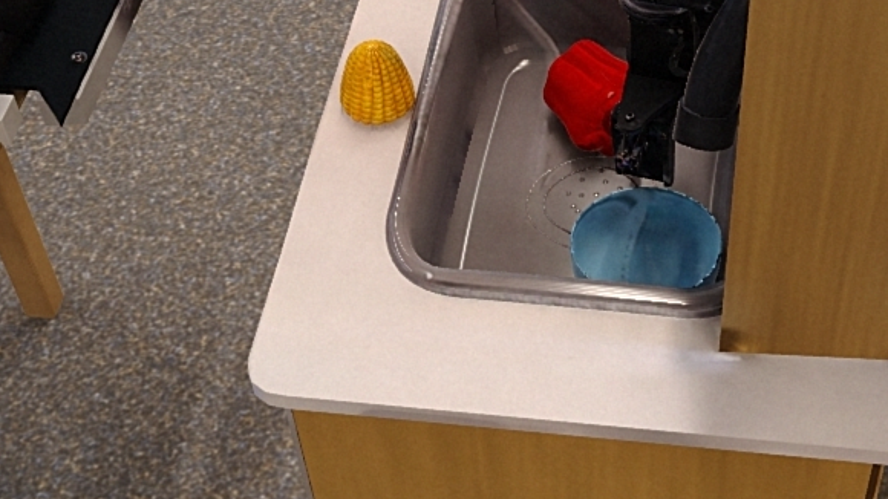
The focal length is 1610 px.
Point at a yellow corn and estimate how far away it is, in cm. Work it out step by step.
Position in the image: (366, 72)
Edge pixels: (377, 39), (377, 125)
Size in the image = 125 - 39 = 86 px
Real size ≈ 4.5 cm
Depth = focal length · real size / size in the image = 1610 · 4.5 / 86 = 84.2 cm
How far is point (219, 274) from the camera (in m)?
1.52
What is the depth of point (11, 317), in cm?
150.2
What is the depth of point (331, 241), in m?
0.79
